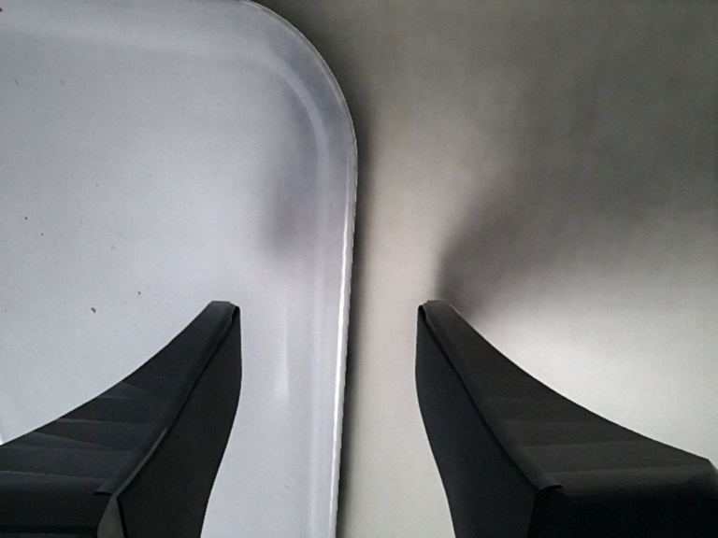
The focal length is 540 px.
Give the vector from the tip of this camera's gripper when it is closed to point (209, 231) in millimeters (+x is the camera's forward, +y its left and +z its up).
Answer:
(23, 34, 27)

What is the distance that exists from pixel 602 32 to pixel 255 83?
0.241 ft

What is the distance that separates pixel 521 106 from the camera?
4.17 inches

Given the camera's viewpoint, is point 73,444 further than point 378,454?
No

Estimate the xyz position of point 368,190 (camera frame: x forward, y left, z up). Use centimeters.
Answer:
(12.7, -0.2, 1.9)

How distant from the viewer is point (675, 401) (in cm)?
11.9

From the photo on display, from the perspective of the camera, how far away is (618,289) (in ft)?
0.372

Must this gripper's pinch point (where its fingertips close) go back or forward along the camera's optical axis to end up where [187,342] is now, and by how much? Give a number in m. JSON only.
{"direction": "back", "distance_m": 0.025}

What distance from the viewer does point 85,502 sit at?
54mm

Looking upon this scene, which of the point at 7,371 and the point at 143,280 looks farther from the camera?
the point at 7,371

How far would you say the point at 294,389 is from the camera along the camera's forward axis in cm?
16.3

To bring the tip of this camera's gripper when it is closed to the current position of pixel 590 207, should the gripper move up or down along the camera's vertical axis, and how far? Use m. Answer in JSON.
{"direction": "up", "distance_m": 0.029}

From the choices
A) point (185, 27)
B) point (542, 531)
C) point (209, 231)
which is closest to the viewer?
point (542, 531)

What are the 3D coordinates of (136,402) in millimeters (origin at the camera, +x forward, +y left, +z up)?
(80, 33, -20)

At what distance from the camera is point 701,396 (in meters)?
0.116

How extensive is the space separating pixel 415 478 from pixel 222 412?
7.9 cm

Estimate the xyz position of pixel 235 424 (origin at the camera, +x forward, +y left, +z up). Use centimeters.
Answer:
(18.0, 4.2, -5.2)

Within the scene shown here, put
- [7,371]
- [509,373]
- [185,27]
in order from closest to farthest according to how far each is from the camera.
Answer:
[509,373] → [185,27] → [7,371]

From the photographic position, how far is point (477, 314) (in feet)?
0.425

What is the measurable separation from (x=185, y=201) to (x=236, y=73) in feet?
0.129

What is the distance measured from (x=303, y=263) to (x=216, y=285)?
1.22 inches

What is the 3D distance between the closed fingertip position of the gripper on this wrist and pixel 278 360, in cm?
4.1

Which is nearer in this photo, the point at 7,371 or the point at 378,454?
the point at 378,454

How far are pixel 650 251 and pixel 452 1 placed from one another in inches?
2.48

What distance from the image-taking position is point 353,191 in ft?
0.375

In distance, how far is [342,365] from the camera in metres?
0.137
